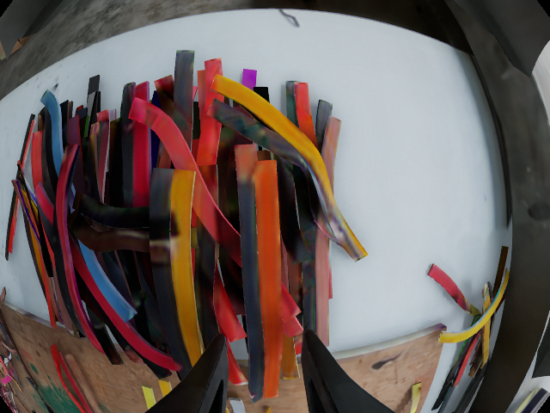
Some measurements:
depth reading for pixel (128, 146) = 89 mm
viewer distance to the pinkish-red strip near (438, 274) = 132 mm
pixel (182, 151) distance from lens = 91 mm
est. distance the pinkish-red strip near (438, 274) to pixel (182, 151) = 179 mm
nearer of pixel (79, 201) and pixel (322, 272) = pixel (79, 201)
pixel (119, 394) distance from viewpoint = 117 mm
